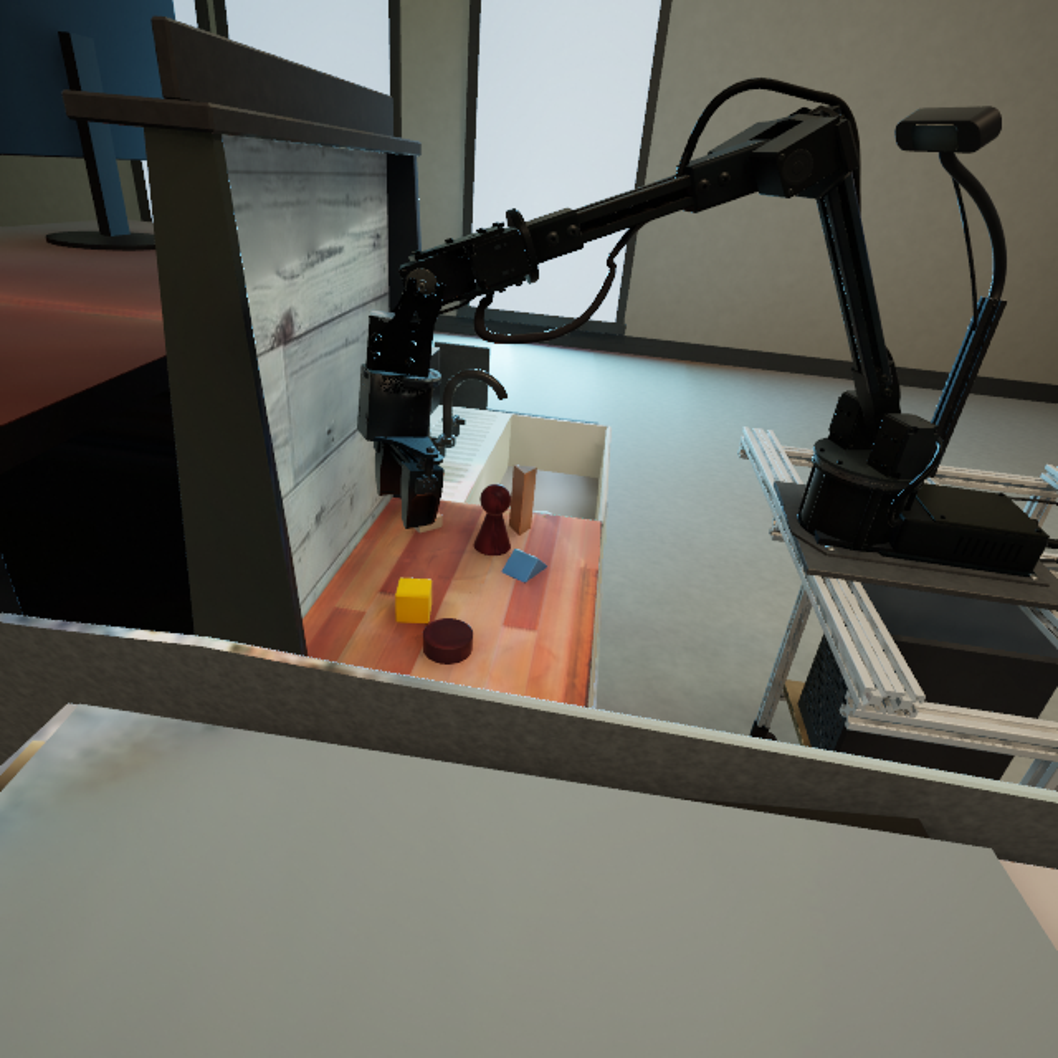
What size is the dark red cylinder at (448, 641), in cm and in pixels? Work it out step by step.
Actual size ≈ 3.9 cm
Endpoints: (423, 641), (472, 641)
Size in the image = 472 - 423 = 49 px
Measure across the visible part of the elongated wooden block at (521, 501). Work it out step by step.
Actual size ≈ 7.8 cm
Endpoints: (518, 535), (525, 466)
Size in the image = √((525 - 518)² + (535 - 466)²) = 69 px
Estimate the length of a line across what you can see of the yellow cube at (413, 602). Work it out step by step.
Actual size ≈ 3.8 cm
Endpoints: (413, 578), (413, 623)
Size in the image = 623 - 578 = 45 px
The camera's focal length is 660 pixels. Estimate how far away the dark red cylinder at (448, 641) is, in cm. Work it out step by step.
Depth = focal length × actual size / size in the image = 660 × 3.9 / 49 = 52.5 cm
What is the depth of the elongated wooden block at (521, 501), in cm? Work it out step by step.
Depth = focal length × actual size / size in the image = 660 × 7.8 / 69 = 74.6 cm
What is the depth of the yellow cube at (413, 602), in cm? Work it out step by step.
Depth = focal length × actual size / size in the image = 660 × 3.8 / 45 = 55.7 cm
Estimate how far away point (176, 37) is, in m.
0.31
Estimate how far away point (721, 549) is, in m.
1.85
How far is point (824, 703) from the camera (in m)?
0.94
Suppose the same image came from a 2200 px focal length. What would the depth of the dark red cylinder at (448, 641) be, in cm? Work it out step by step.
Depth = focal length × actual size / size in the image = 2200 × 3.9 / 49 = 175.1 cm
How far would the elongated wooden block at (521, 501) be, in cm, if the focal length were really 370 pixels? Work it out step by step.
Depth = focal length × actual size / size in the image = 370 × 7.8 / 69 = 41.8 cm
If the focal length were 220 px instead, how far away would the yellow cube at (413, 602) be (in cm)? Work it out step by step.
Depth = focal length × actual size / size in the image = 220 × 3.8 / 45 = 18.6 cm
